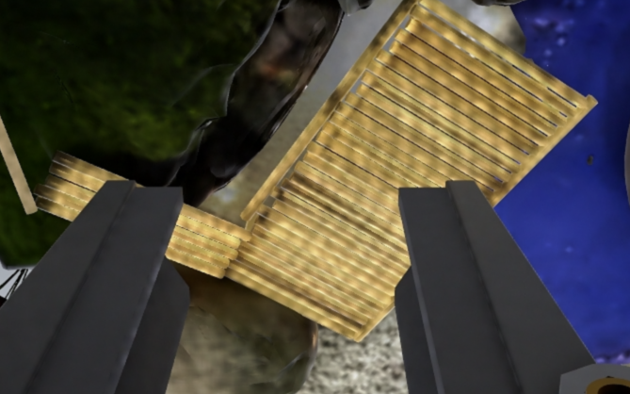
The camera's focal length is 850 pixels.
The tan bamboo bridge deck at (320, 264) appears at a camera distance of 0.241 meters.
The tan bamboo bridge deck at (320, 264) and the point at (587, 102) sit about 0.084 meters from each other.
Checking the point at (587, 102) against the point at (563, 222), the farther from the camera turns out to be the point at (563, 222).
Relative to the camera, the point at (205, 61) sits at a depth of 0.207 meters.
The straight-line distance between the point at (565, 329) and the point at (205, 61) is 0.134 meters.
